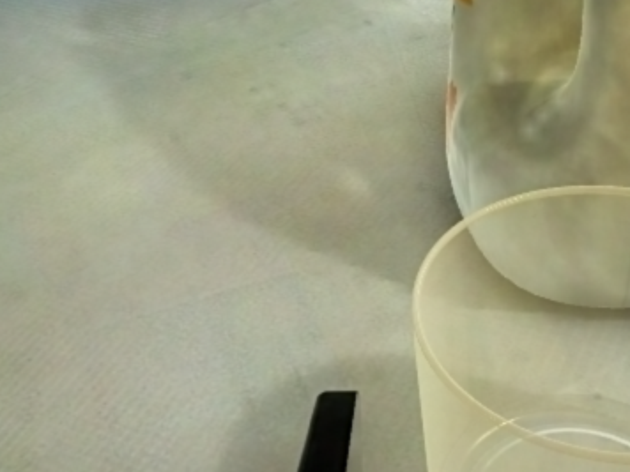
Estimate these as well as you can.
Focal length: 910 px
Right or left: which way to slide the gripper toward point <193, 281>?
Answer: Left
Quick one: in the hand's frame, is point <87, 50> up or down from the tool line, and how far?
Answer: Up: 0.051m
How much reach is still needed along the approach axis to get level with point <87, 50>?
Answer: 0.202m
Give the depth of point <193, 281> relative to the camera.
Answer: 0.246m
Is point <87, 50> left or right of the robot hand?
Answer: Left
